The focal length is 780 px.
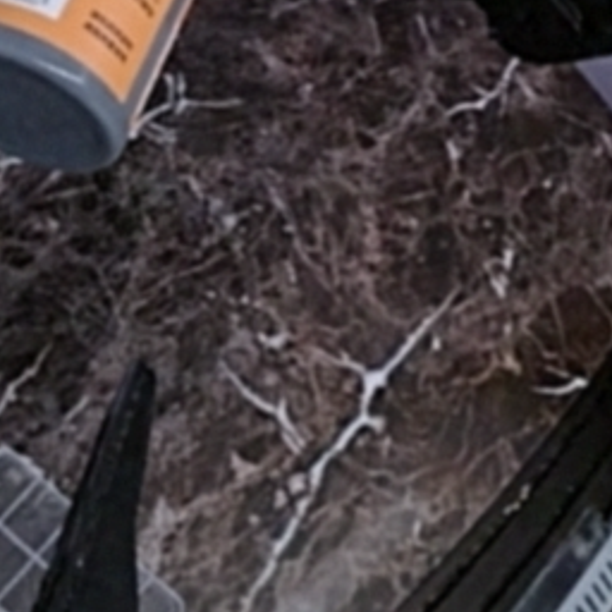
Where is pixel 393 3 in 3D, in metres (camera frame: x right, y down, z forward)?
(0.081, -0.255, 0.627)

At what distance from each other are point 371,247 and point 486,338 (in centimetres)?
10.3

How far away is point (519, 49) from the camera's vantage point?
0.34 metres

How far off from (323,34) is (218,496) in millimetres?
359

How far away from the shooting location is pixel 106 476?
0.14 meters

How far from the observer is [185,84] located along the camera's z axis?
0.51 metres

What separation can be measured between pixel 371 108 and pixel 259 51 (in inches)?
3.66

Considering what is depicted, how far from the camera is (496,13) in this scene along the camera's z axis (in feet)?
1.08

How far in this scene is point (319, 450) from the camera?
0.45 meters

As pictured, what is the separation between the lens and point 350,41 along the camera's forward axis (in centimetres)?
58.6

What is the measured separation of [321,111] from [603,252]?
10.47 inches

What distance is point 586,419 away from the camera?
1.829 feet

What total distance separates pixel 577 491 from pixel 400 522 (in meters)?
0.16

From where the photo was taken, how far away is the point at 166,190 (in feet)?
1.54

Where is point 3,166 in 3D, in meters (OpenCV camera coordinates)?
(-0.177, -0.085, 0.430)

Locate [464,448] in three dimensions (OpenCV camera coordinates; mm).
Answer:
(105, 91, 493)

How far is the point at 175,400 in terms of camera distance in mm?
423

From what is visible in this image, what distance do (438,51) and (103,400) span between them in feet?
1.34
